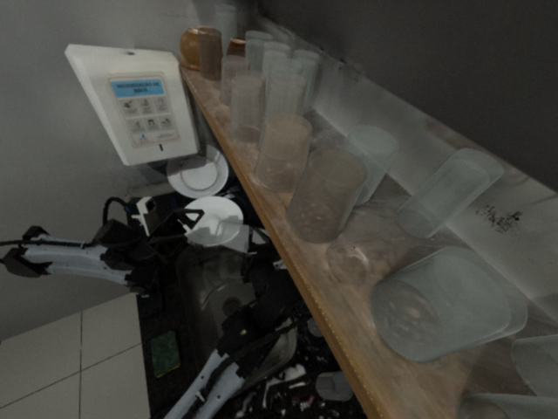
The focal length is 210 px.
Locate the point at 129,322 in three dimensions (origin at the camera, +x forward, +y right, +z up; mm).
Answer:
(1455, -1026, -775)

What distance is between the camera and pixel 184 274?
95.9 centimetres

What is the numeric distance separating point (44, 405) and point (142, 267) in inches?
52.05

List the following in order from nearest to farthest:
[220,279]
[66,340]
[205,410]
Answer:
1. [205,410]
2. [220,279]
3. [66,340]

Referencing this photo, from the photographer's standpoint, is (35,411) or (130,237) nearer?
(130,237)

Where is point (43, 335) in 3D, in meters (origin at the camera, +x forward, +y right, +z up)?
(1.345, -1.497, -0.799)

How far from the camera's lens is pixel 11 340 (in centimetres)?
130.8

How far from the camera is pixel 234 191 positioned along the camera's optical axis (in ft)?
3.750

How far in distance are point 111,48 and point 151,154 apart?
310mm

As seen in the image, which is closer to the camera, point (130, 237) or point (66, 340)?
point (130, 237)

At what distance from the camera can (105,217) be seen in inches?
19.63

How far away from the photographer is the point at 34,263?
550mm

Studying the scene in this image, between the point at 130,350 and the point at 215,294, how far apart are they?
94.0 centimetres

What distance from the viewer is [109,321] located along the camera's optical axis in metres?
1.442

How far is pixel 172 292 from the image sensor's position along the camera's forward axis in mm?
781

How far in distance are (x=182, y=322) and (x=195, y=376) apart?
0.165m

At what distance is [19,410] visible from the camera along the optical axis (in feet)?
3.724
